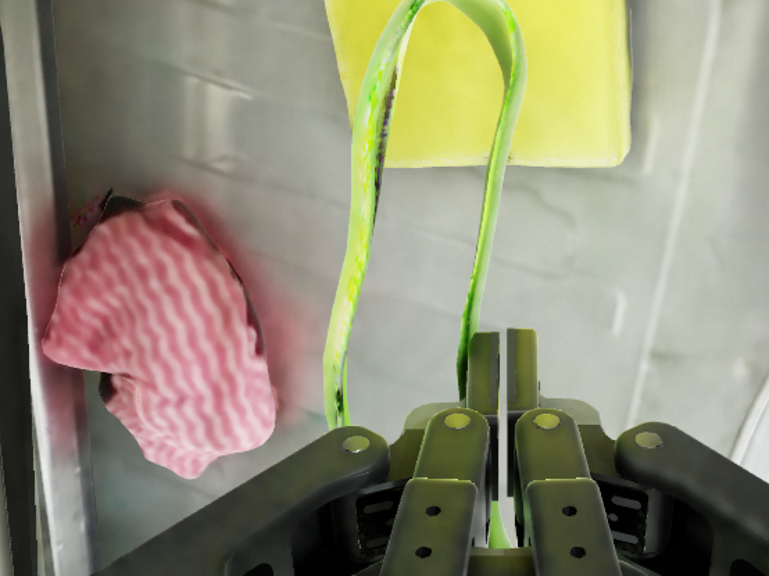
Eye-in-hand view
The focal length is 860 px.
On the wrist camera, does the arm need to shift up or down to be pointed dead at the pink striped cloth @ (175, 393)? down
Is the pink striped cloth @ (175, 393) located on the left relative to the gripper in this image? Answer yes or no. yes
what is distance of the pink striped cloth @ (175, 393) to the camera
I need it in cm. 31.0
